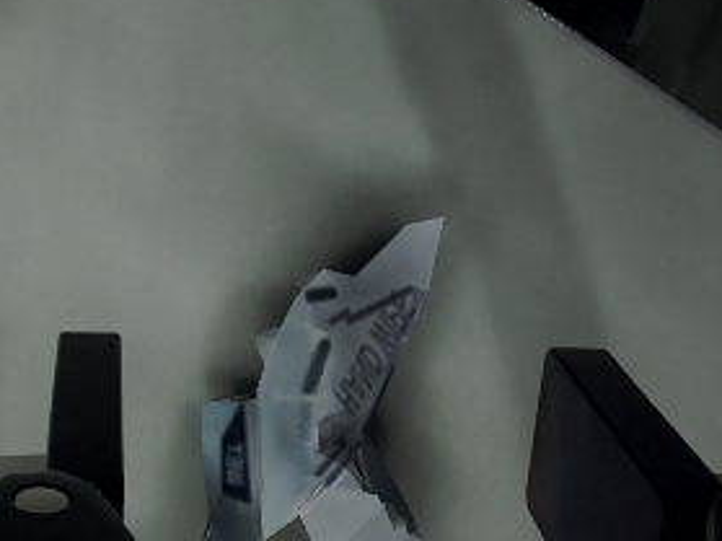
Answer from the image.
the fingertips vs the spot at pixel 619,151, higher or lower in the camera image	lower
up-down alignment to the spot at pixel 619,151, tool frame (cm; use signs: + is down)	-2.1
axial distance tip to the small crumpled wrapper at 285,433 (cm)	1.6
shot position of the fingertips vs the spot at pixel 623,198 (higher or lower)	lower
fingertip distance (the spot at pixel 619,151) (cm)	6.4
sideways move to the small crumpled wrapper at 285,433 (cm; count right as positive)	-0.2
